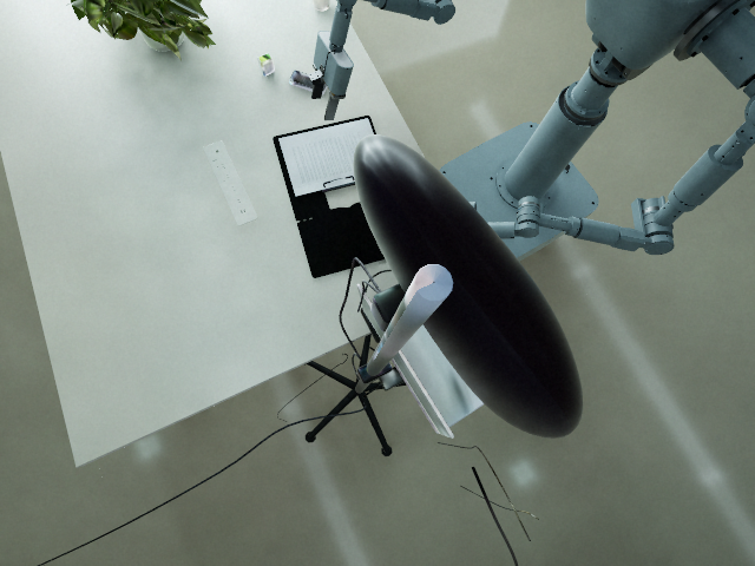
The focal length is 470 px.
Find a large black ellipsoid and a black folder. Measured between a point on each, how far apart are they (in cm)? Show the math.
Large black ellipsoid: pixel (536, 364), depth ≈ 54.1 cm
Black folder: pixel (332, 236), depth ≈ 140.0 cm
Difference in the image plane ≈ 39.6 cm
Depth difference = 140.0 − 54.1 = 85.9 cm
Straight-line distance = √(difference in the image plane² + depth difference²) = √(39.6² + 85.9²) = 94.6 cm
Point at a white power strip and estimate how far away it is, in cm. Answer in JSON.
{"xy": [243, 210], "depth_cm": 140.8}
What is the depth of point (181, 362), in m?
1.265
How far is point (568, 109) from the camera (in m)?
1.459
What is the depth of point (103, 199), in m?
1.391
